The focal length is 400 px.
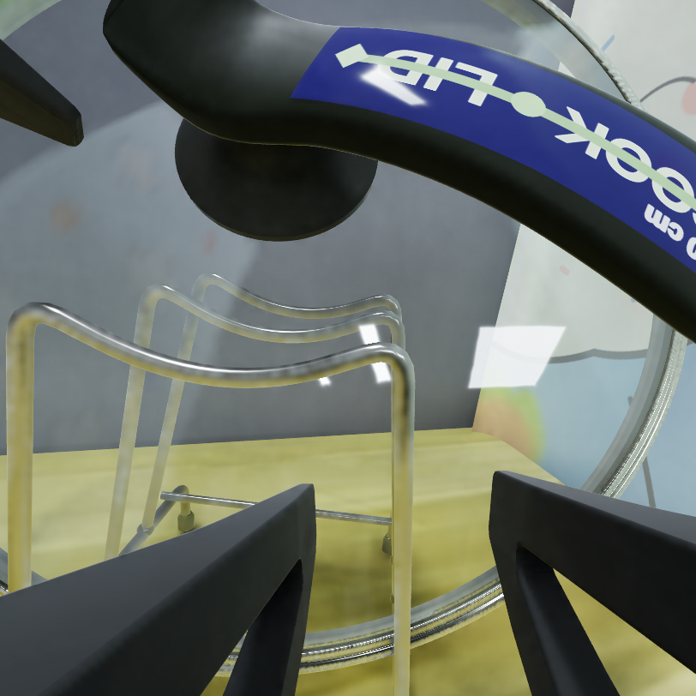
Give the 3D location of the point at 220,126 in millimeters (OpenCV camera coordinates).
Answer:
(-30, -53, 104)

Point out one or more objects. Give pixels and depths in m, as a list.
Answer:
- silver wire lid rack (110,345): 0.085 m

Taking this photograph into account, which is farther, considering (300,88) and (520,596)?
(300,88)

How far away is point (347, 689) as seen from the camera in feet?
0.458

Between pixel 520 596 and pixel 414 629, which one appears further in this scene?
pixel 414 629

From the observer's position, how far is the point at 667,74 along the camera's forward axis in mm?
260

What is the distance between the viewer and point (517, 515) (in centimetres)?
5.9

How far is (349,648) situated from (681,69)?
0.365 meters

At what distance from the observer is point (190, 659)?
0.095 ft

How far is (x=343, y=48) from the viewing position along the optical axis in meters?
0.094

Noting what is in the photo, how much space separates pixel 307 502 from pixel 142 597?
43 mm

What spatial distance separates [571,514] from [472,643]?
162mm

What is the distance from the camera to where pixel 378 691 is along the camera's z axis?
13.9cm

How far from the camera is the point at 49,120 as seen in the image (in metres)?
0.090

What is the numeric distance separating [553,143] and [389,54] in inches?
1.56

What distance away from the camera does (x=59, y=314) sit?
85mm

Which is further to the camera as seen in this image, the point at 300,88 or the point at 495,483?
the point at 300,88

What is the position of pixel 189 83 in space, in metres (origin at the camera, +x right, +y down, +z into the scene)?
(-0.037, -0.062, 0.103)
